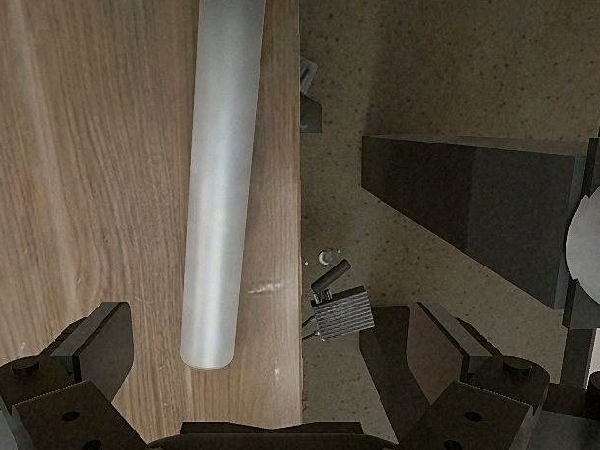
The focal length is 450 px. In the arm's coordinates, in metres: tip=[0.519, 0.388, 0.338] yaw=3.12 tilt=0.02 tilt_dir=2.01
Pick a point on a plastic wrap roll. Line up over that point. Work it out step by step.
Plastic wrap roll: at (237, 5)
Spot straight below the gripper: (266, 199)
Gap right in the image ~ -0.020 m
Gap up in the image ~ 0.139 m
Image right, in the arm's axes = (cos(yaw), sin(yaw)) = (cos(3.12), sin(3.12)) = (-1.000, 0.022)
Image up, in the arm's axes = (-sin(yaw), cos(yaw)) = (-0.022, -1.000)
Move = gap right * image right + gap up * image up = -0.020 * (-1.000, 0.022) + 0.139 * (-0.022, -1.000) = (0.017, -0.139) m
New position = tip + move = (0.519, 0.388) + (0.017, -0.139) = (0.536, 0.249) m
Distance to move = sqrt(0.017**2 + (-0.139)**2) = 0.140 m
Lined up before the move (within 0.02 m)? 0.140 >= 0.02, so no
